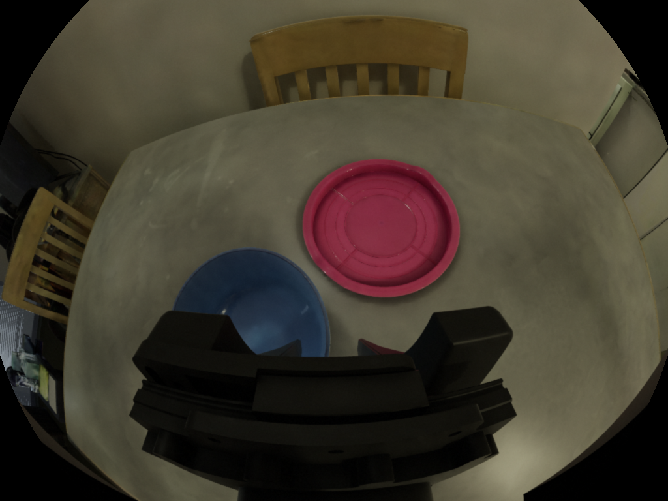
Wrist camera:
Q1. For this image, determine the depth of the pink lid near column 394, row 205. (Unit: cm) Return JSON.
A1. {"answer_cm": 27.8}

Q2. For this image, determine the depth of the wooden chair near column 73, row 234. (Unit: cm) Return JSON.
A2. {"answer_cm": 51.7}

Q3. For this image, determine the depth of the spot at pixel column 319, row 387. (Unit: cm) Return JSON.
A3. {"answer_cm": 3.6}

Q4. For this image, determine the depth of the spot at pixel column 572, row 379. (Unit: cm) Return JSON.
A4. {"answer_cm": 15.7}

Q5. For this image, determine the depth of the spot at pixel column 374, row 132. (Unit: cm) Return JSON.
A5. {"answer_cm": 33.8}

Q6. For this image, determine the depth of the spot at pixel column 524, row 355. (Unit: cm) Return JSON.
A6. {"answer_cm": 18.7}

